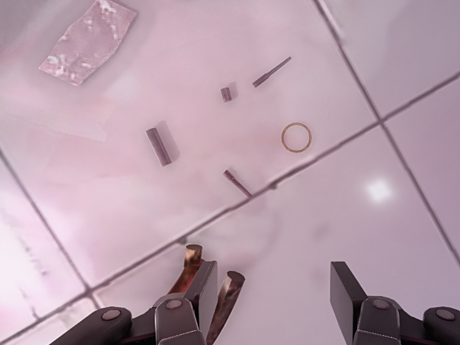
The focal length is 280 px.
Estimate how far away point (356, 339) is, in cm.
7.4
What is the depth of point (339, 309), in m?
0.122
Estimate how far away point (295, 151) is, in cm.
24.0
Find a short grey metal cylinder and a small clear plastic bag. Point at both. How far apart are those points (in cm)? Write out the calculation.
Short grey metal cylinder: at (153, 138), depth ≈ 23.4 cm
Small clear plastic bag: at (74, 67), depth ≈ 23.7 cm
Gap across the image ≈ 9.1 cm
Depth gap = 23.7 − 23.4 = 0.3 cm
Total distance = √(gap across the image² + depth gap²) = √(9.1² + 0.3²) = 9.1 cm
